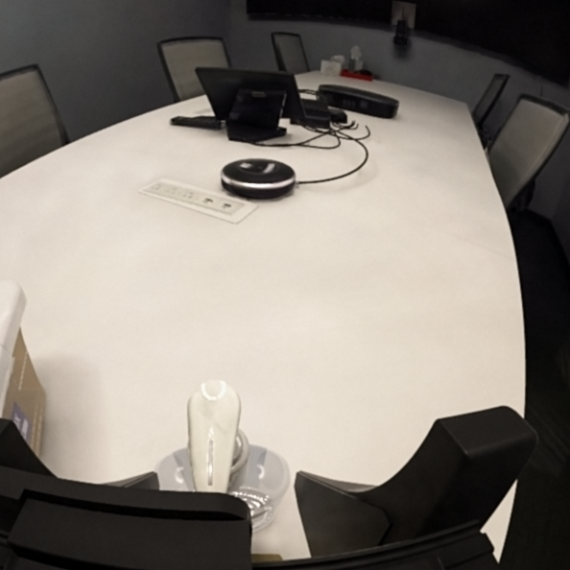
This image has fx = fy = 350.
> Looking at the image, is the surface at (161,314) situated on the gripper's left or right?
left
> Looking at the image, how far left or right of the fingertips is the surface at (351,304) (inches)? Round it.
right: 6 in
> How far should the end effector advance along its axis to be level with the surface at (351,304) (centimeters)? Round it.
25 cm
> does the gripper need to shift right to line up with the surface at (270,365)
yes
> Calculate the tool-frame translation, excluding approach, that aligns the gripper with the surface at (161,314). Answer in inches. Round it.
left: 3 in / down: 1 in
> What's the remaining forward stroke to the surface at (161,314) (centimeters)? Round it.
25 cm
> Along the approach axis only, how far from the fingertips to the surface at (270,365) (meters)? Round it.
0.18 m
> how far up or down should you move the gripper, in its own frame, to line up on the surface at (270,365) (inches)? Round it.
down: 2 in
